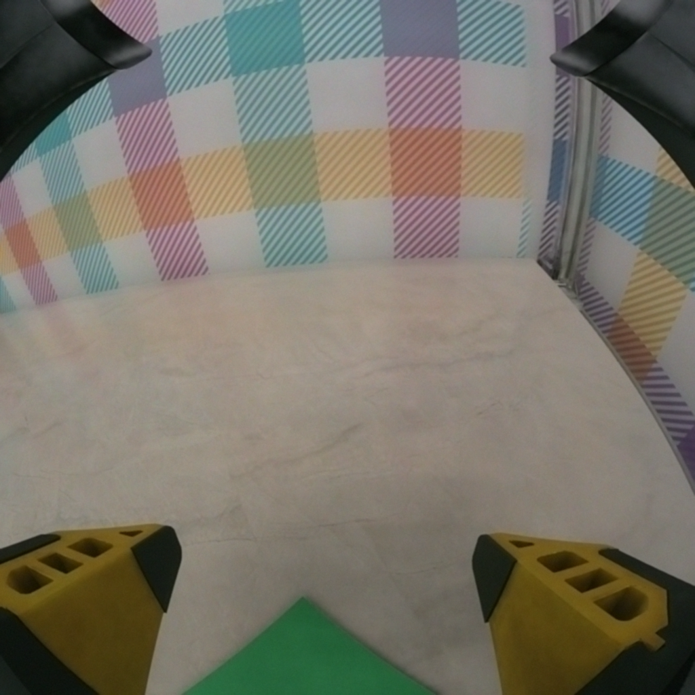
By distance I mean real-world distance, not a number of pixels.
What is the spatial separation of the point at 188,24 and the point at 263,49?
0.107 meters

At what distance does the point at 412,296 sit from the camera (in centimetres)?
34.7

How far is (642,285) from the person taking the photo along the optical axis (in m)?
0.277

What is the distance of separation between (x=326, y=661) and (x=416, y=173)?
0.448 meters

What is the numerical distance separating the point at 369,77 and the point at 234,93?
0.156 m

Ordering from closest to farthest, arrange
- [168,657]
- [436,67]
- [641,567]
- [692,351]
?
[641,567] < [168,657] < [692,351] < [436,67]

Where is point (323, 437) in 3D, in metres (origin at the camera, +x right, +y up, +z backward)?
(-0.016, -0.060, -0.222)

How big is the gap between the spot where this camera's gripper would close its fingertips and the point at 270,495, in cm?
11.3

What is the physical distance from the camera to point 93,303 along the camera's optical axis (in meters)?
0.424

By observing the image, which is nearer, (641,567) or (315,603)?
(641,567)

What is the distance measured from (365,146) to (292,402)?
11.77 inches

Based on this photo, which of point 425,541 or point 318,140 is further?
point 318,140

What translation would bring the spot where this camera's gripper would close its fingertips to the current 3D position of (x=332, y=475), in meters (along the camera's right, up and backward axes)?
(-0.001, -0.018, -0.111)

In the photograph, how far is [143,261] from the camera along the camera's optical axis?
0.446m

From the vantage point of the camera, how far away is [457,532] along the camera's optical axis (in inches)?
6.37

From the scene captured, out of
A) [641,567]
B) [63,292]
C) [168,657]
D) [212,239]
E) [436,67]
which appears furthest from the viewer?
[63,292]

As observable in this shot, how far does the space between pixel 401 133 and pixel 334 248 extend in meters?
0.171

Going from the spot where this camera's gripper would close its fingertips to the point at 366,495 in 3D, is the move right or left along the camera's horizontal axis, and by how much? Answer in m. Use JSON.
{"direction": "right", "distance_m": 0.019}

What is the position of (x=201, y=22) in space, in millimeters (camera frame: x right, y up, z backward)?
(-170, 377, -242)

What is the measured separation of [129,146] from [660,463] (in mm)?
645

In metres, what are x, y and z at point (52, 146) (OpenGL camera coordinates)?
(-0.442, 0.301, -0.313)

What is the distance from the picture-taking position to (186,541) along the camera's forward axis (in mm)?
165

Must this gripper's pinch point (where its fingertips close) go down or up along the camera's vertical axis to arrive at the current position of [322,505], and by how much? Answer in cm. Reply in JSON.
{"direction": "down", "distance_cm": 3.1}

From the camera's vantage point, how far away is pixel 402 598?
0.137 metres

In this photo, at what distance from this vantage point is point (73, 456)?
211 millimetres

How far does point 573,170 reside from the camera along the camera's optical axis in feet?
1.068

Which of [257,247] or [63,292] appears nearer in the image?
[257,247]
